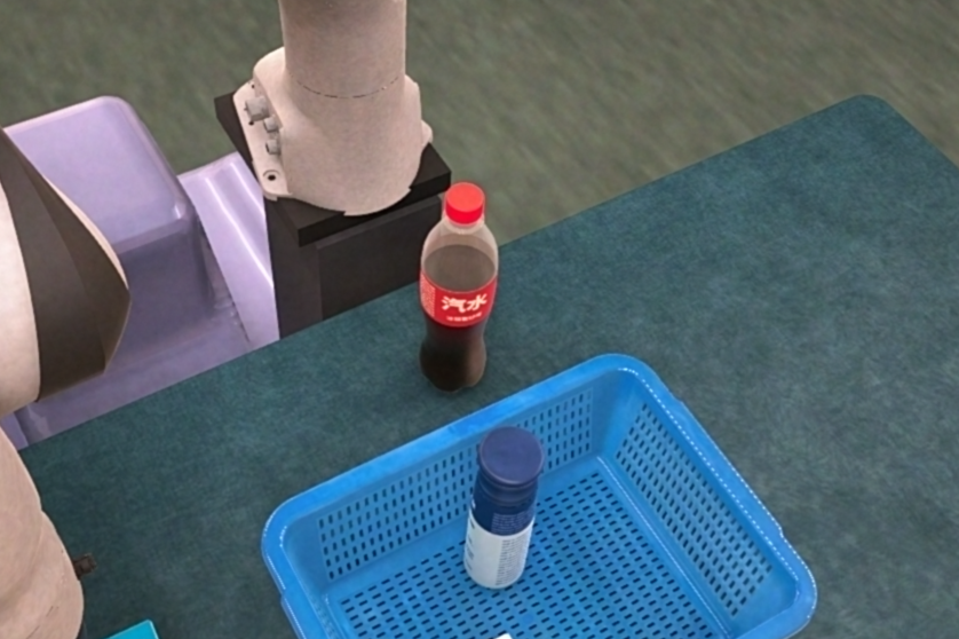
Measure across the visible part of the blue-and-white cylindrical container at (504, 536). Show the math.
Real size ≈ 4.9 cm
Endpoints: (466, 531), (529, 540)
Size in the image = √((529 − 466)² + (540 − 531)²) = 64 px
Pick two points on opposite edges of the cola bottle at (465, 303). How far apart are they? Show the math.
Real size ≈ 5.9 cm
Endpoints: (421, 298), (491, 306)
Size in the image = √((491 − 421)² + (306 − 298)²) = 70 px
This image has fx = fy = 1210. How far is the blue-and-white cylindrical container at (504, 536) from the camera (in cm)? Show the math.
Depth = focal length × real size ÷ size in the image = 1210 × 4.9 ÷ 64 = 92.6 cm
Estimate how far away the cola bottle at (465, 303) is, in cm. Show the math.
Depth = focal length × real size ÷ size in the image = 1210 × 5.9 ÷ 70 = 102.0 cm
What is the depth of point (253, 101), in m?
1.192
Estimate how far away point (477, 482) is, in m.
0.878
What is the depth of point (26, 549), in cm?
49.3
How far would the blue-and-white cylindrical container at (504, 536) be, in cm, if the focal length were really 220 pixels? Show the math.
Depth = focal length × real size ÷ size in the image = 220 × 4.9 ÷ 64 = 16.8 cm
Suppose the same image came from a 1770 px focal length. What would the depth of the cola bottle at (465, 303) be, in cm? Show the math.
Depth = focal length × real size ÷ size in the image = 1770 × 5.9 ÷ 70 = 149.2 cm
